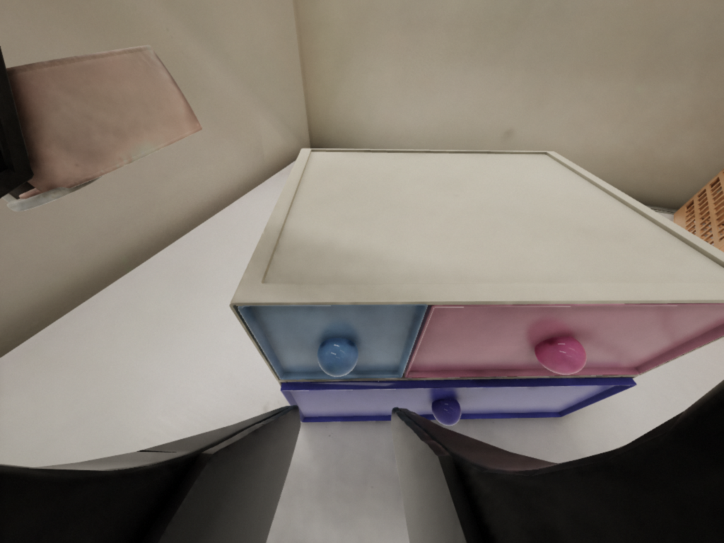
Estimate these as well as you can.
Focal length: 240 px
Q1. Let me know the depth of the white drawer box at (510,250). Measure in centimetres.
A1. The camera is 12 cm from the white drawer box at (510,250).

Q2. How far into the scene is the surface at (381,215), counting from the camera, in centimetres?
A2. Looks like 14 cm.

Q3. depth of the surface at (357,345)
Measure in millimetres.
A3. About 121 mm from the camera.

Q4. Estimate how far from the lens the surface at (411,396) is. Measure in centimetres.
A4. Somewhere near 17 cm.

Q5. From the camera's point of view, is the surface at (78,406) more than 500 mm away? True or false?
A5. false

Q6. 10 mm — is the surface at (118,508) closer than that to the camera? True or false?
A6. false

